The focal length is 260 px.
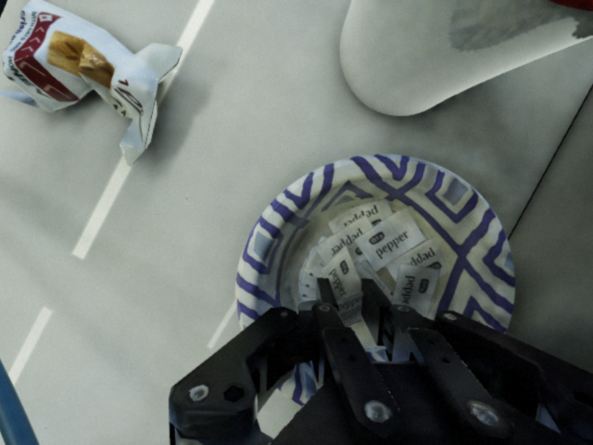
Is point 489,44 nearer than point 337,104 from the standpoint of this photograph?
Yes

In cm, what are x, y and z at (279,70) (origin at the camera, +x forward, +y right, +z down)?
(15.8, -1.0, -9.1)

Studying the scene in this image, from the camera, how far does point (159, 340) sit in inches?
6.99

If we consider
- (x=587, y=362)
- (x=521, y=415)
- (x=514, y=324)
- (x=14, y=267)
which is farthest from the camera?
(x=14, y=267)

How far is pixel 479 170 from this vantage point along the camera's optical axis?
16.9 centimetres

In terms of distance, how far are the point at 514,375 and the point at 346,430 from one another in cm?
7.6

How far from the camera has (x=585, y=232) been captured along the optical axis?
13.3cm

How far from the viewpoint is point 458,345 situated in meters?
0.111

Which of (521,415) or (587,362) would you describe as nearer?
(521,415)

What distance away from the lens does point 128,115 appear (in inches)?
6.08

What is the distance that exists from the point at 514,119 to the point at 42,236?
1.012 feet

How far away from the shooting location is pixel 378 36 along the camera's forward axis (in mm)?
103

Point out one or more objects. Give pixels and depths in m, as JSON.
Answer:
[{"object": "crumpled white wrapper", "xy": [49, 45], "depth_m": 0.131}]

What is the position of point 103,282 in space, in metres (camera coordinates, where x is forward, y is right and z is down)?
(0.171, -0.127, 0.039)

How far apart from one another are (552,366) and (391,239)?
9.1 cm

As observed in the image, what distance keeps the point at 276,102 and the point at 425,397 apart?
157 mm

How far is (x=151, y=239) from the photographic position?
16.8 cm

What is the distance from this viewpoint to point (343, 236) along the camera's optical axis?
0.164 m
